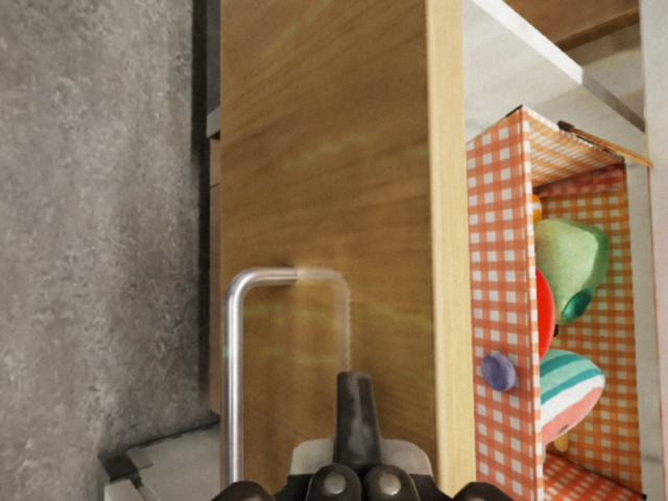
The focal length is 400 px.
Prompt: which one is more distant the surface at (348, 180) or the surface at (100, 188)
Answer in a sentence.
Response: Of the surface at (348, 180) and the surface at (100, 188), the one farther from the camera is the surface at (100, 188).

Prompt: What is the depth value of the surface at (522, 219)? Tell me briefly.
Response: The surface at (522, 219) is at a depth of 0.199 meters.

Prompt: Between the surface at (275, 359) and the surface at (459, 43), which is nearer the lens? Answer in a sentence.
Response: Of the two, the surface at (459, 43) and the surface at (275, 359), the one nearest the camera is the surface at (459, 43).

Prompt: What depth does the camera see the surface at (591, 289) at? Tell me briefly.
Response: The depth of the surface at (591, 289) is 0.287 meters.

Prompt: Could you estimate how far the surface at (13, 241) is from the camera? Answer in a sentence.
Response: The picture puts the surface at (13, 241) at a depth of 0.714 meters.

